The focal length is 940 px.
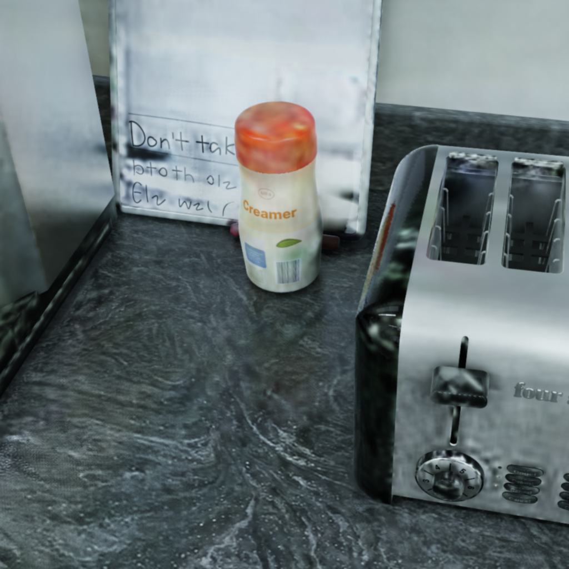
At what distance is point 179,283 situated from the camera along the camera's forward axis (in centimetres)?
93.0

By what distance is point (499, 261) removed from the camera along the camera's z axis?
0.64 meters

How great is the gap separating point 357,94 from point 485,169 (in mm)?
211

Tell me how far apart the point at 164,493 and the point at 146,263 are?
0.970ft

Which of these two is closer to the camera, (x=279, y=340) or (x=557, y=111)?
(x=279, y=340)

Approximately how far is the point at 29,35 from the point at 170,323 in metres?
0.28

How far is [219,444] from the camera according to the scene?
0.77m

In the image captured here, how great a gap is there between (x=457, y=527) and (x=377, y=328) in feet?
0.60

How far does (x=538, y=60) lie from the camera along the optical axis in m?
0.92

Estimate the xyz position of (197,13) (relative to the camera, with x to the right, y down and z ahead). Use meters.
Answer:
(-0.086, -0.268, 0.928)

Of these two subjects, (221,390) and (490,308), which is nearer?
(490,308)

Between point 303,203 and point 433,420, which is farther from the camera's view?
point 303,203

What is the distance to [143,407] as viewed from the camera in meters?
0.80

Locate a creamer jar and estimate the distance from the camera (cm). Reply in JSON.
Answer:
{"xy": [292, 234], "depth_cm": 86.2}

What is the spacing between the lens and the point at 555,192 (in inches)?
29.25

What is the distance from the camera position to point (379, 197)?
1033 millimetres

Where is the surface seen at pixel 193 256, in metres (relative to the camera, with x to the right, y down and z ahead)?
(-0.093, -0.028, 0.963)

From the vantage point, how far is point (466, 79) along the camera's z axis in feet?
3.12
